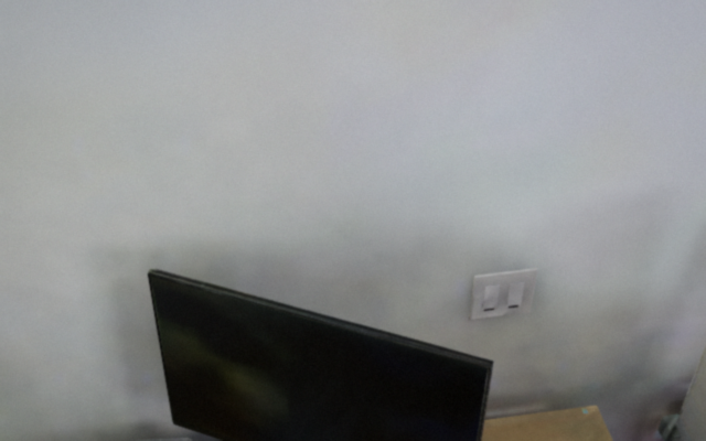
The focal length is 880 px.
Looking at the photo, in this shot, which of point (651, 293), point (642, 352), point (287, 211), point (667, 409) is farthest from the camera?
point (667, 409)

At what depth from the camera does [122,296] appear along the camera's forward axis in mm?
1462

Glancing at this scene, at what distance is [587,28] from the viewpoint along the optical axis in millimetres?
1256

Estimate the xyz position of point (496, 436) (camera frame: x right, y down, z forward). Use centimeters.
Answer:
(28.0, 41.9, 170.6)

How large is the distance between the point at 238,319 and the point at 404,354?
0.846 feet

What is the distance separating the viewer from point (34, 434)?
5.451 feet

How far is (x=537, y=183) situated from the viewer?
4.709ft

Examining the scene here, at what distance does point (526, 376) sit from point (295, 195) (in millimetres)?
689

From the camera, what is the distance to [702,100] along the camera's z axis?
1374 mm

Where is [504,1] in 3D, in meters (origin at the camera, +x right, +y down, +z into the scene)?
(0.209, -0.301, 1.208)

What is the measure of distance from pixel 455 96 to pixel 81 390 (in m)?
0.868

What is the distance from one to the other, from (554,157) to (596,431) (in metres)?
0.618

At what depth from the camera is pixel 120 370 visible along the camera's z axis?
158.1 cm

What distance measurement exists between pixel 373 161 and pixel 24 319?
2.106 feet

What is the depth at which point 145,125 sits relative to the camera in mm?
1252

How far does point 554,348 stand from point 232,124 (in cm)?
82.7

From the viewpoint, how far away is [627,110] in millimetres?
1364

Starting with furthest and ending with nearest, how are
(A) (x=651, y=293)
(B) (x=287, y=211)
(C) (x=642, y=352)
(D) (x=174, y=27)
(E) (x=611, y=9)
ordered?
(C) (x=642, y=352) > (A) (x=651, y=293) > (B) (x=287, y=211) > (E) (x=611, y=9) > (D) (x=174, y=27)

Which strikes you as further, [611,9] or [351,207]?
[351,207]

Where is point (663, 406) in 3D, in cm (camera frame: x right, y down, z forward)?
(67.7, 40.5, 191.2)

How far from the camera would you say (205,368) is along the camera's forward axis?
4.602 feet

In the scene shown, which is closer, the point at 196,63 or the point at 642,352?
the point at 196,63

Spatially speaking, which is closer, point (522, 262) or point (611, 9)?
point (611, 9)
